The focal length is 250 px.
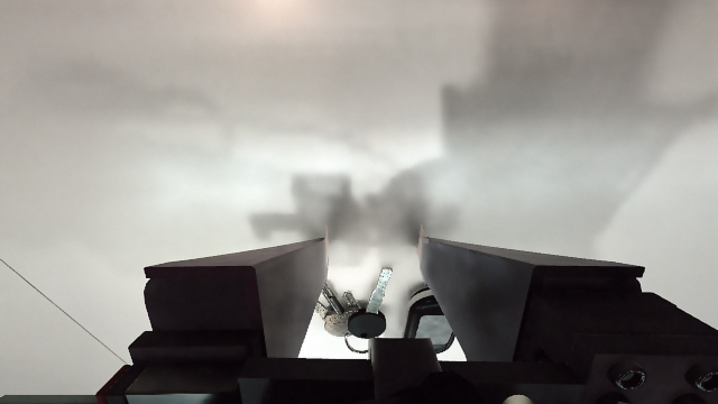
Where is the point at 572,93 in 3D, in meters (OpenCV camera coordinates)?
(0.078, -0.040, 0.091)

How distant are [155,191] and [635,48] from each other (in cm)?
19.7

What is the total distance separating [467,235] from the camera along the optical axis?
5.18 inches

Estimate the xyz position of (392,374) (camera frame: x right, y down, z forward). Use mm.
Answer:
(4, 23, 33)

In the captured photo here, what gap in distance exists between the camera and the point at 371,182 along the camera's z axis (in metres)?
0.11

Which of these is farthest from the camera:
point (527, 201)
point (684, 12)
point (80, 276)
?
point (80, 276)

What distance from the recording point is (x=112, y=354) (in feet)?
0.71

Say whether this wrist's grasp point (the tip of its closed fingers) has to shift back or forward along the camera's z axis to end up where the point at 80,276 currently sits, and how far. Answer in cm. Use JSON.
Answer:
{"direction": "forward", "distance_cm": 2.4}

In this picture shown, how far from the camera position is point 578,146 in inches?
4.04

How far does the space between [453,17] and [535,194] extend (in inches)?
3.34

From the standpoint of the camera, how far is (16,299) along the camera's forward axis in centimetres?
17.2

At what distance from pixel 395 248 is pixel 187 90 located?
117 millimetres

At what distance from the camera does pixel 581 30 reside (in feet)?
0.26

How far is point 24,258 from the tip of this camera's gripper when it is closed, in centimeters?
20.7

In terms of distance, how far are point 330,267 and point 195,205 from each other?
78 mm

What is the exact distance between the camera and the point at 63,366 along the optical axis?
234 millimetres

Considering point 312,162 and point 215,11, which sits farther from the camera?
point 312,162

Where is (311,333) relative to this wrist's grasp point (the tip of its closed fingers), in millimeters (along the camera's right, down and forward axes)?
(-45, 80, 61)

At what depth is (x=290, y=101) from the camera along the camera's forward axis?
0.09 metres

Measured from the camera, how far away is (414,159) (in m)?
0.11

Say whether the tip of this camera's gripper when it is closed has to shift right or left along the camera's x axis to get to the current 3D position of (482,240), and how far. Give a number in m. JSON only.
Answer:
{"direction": "right", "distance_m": 0.059}

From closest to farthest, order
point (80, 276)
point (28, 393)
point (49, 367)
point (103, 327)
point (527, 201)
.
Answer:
point (527, 201) → point (80, 276) → point (103, 327) → point (49, 367) → point (28, 393)

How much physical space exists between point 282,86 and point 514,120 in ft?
0.29

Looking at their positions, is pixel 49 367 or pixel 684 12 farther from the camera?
pixel 49 367

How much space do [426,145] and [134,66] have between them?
0.11 m

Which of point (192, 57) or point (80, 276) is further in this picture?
point (80, 276)

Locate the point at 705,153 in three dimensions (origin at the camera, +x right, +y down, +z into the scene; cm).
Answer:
(14.4, -2.0, 10.3)
